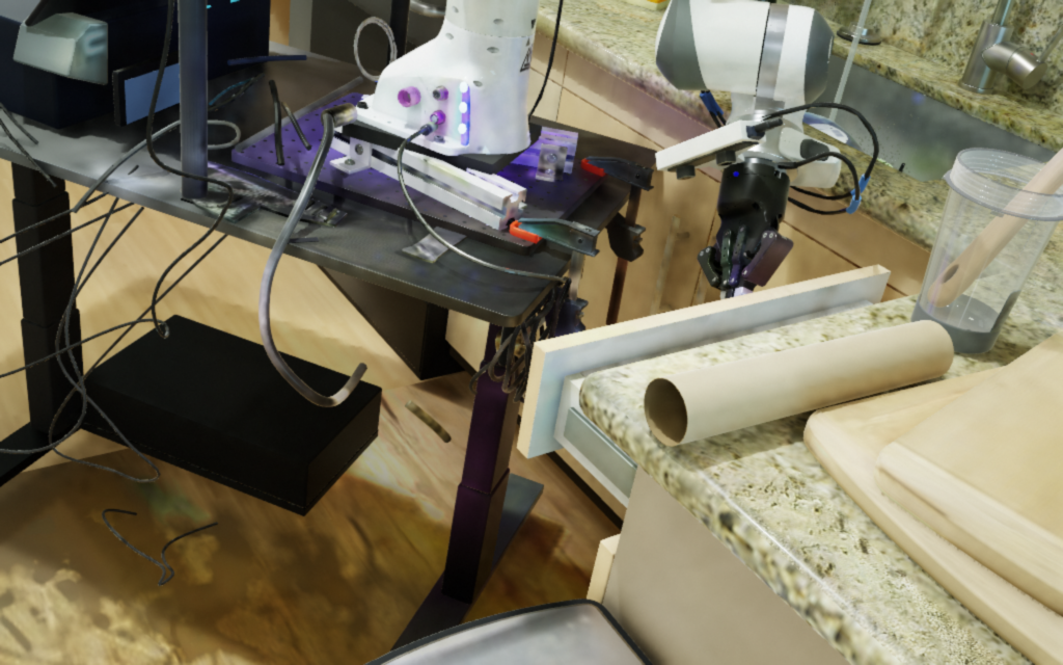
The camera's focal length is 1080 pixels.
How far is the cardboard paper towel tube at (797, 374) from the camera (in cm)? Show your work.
True span ≈ 4.7 cm
Edges: (792, 349), (805, 411)
Span in pixels = √((805 - 792)² + (411 - 349)²) = 63 px
Depth = focal length × true span / span in pixels = 1080 × 4.7 / 63 = 80.6 cm
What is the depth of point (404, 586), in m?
1.78
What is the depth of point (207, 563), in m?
1.76
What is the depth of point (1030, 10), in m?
1.70
